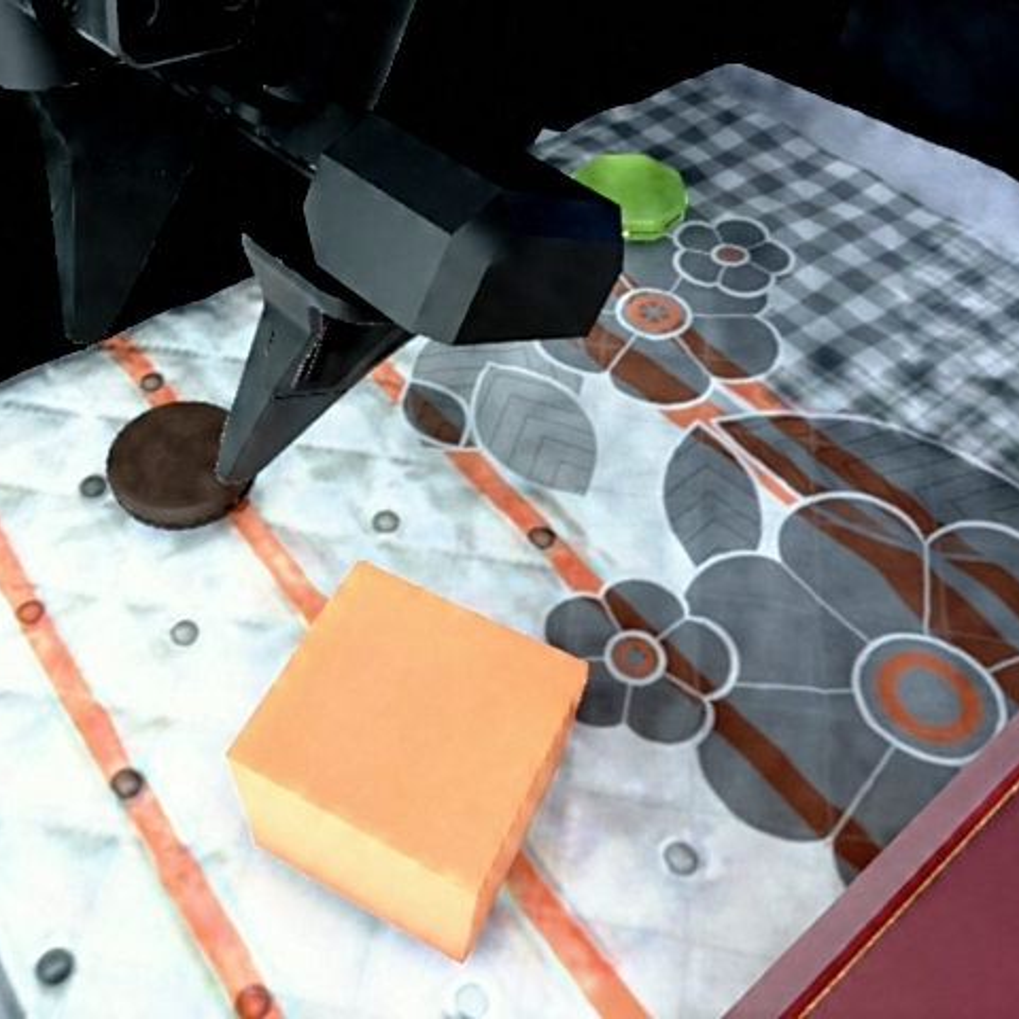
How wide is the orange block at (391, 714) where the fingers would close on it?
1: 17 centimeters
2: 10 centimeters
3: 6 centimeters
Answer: 3
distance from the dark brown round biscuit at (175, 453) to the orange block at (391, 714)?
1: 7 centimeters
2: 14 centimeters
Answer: 2
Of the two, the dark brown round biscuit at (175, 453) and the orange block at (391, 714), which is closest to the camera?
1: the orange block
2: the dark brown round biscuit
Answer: 1
